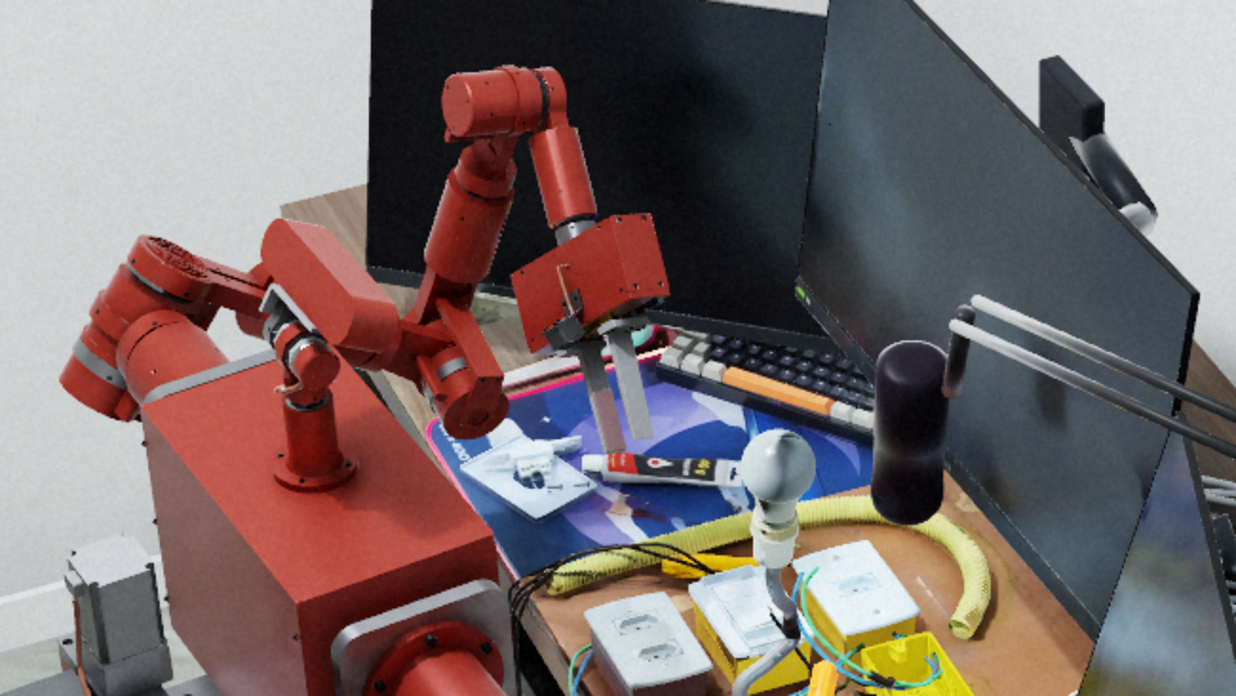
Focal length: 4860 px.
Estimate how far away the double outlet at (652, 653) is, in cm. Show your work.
True size ≈ 8.8 cm
Endpoints: (607, 682), (689, 631)
Size in pixels = sqrt((689 - 607)^2 + (682 - 631)^2) = 97 px
Distance from the camera = focal length * true size / size in pixels = 4860 * 8.8 / 97 = 440.9 cm
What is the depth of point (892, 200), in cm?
426.5
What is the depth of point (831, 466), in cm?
459.7
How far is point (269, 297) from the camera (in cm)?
373.4
